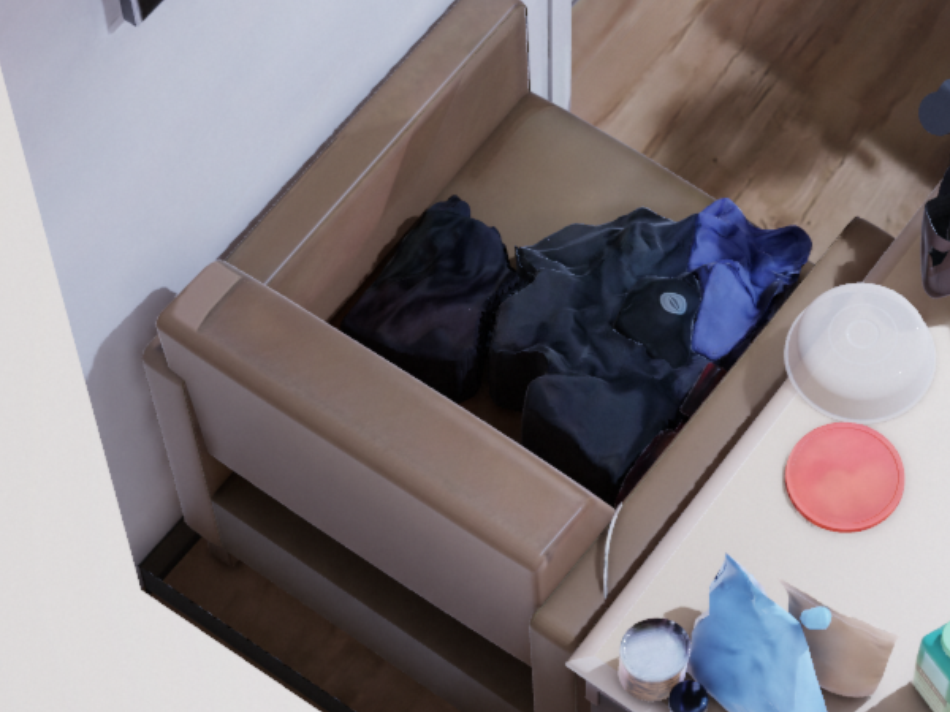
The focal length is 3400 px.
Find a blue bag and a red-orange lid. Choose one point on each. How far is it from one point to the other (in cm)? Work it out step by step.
Blue bag: at (729, 663), depth ≈ 425.0 cm
Red-orange lid: at (825, 492), depth ≈ 443.8 cm
Difference across the image ≈ 23.2 cm
Depth difference = 443.8 - 425.0 = 18.8 cm
Total distance = sqrt(difference across the image^2 + depth difference^2) = sqrt(23.2^2 + 18.8^2) = 29.9 cm
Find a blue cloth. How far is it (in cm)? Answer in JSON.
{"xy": [746, 274], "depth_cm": 481.5}
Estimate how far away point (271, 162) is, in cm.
469.9
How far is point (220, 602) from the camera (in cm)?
517.1
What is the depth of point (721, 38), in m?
5.733
